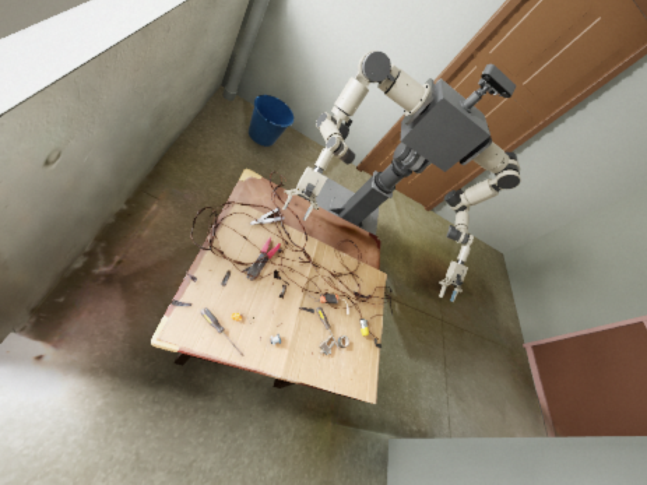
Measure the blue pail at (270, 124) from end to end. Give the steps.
Actual span ≈ 36.6 cm
Endpoints: (266, 146), (276, 97)
Apparent span = √((276 − 266)² + (146 − 97)²) = 50 px
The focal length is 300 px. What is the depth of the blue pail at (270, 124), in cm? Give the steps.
Depth = focal length × actual span / apparent span = 300 × 36.6 / 50 = 219.6 cm
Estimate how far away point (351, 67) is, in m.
2.153
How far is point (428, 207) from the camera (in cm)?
310.4
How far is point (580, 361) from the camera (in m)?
2.514
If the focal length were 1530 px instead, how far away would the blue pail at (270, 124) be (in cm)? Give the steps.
Depth = focal length × actual span / apparent span = 1530 × 36.6 / 50 = 1120.0 cm
